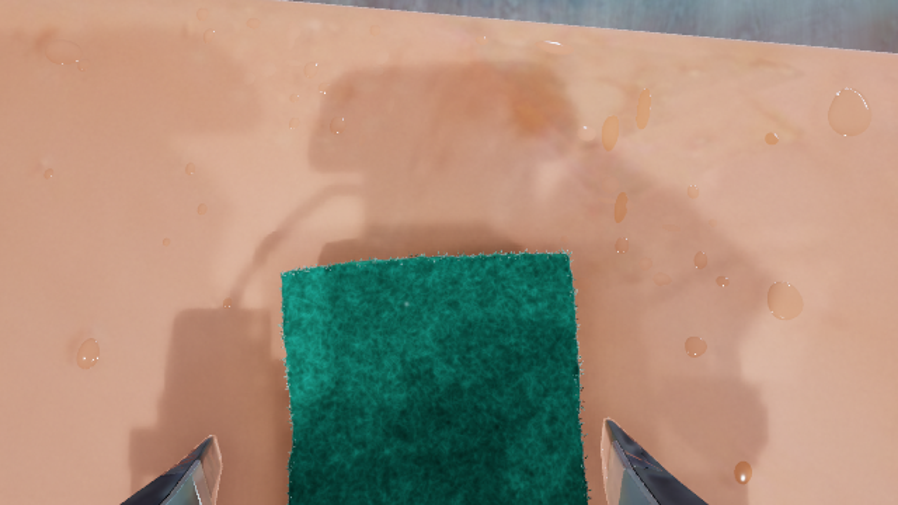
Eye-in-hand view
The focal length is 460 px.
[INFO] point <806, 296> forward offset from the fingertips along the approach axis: 0.03m
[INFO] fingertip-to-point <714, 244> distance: 0.10m
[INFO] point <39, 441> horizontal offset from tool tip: 0.11m to the left
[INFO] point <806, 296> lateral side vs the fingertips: right
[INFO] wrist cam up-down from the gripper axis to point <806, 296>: 0.02m up
